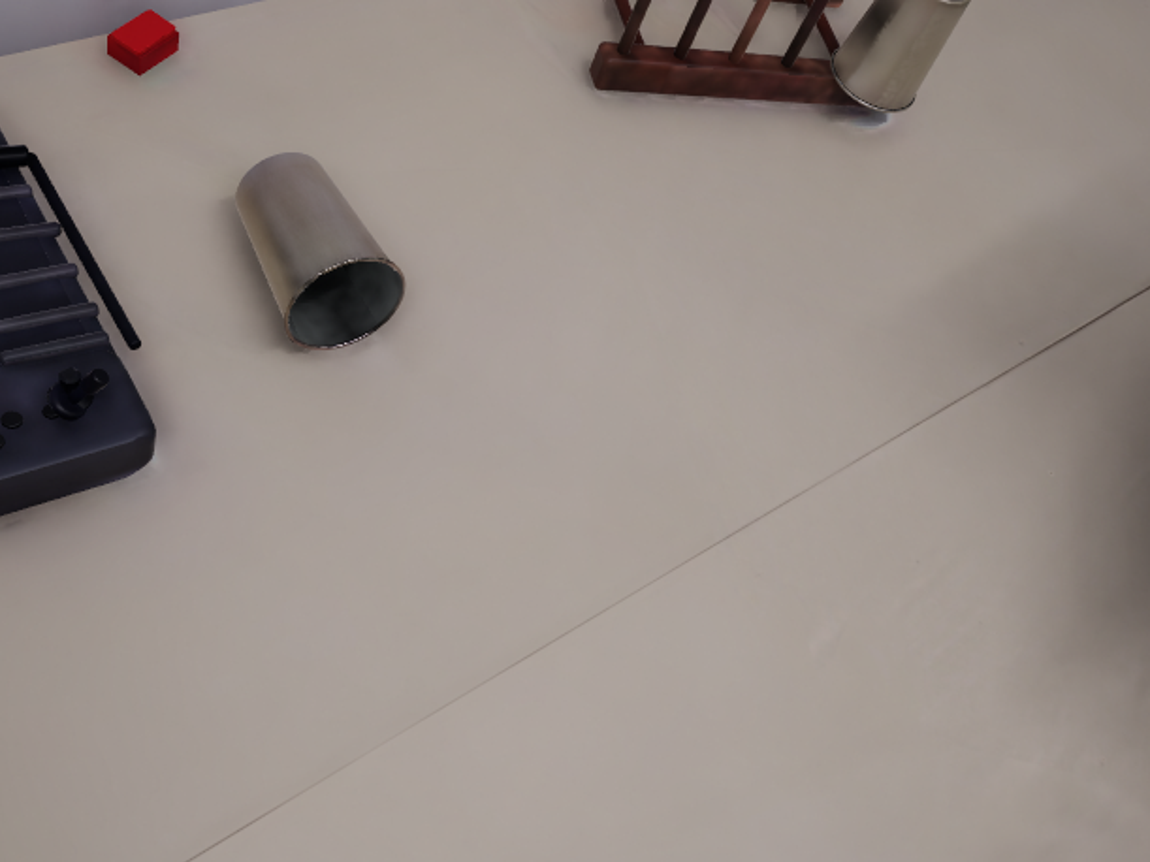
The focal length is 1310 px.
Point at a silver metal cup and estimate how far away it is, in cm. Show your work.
Location: (343, 281)
Edges: (246, 173), (368, 335)
Span in pixels = √((368 − 246)² + (335 − 173)²) = 203 px
True span ≈ 9.6 cm
Distance from the camera = focal length × true span ÷ span in pixels = 1310 × 9.6 ÷ 203 = 62.0 cm
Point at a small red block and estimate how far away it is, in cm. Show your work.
Location: (145, 44)
Edges: (117, 60), (171, 24)
Span in pixels = √((171 − 117)² + (60 − 24)²) = 65 px
True span ≈ 3.5 cm
Distance from the camera = focal length × true span ÷ span in pixels = 1310 × 3.5 ÷ 65 = 70.5 cm
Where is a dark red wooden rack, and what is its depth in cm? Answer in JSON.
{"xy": [686, 66], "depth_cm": 80.0}
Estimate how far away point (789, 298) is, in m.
0.754
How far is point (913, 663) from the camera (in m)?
0.641
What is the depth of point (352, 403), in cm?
62.4
